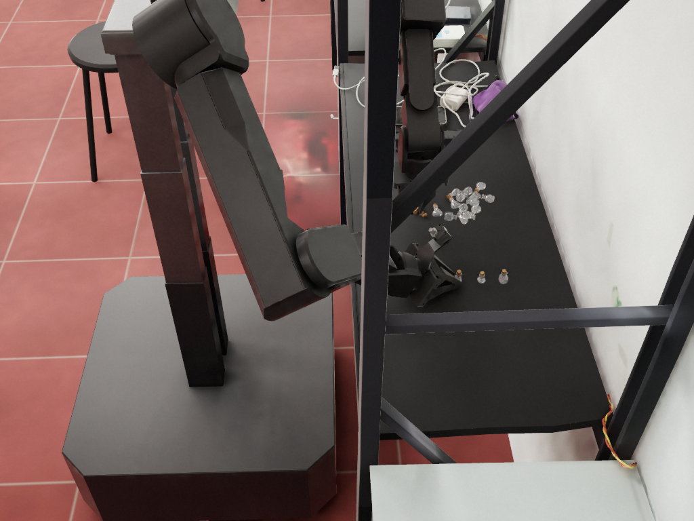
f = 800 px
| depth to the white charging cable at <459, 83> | 1.88 m |
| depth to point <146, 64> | 1.29 m |
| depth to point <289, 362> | 1.94 m |
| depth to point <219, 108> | 1.05 m |
